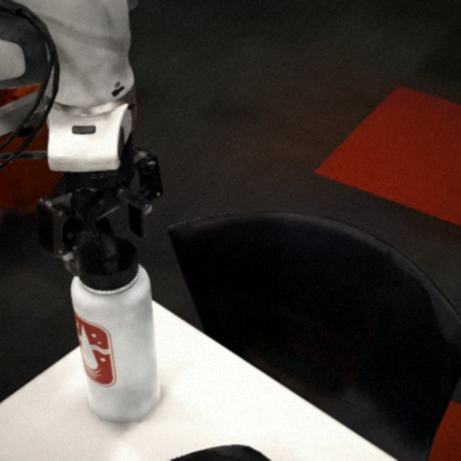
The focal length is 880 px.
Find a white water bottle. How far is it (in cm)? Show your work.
Pixel: (107, 363)
Endpoints: (81, 352), (155, 340)
Size in the image = sqrt((155 - 81)**2 + (352 - 340)**2) = 75 px
True size ~ 8.8 cm
Distance = focal length * true size / size in the image = 880 * 8.8 / 75 = 103.3 cm
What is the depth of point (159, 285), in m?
2.342
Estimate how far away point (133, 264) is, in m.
0.975
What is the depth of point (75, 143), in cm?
79.9
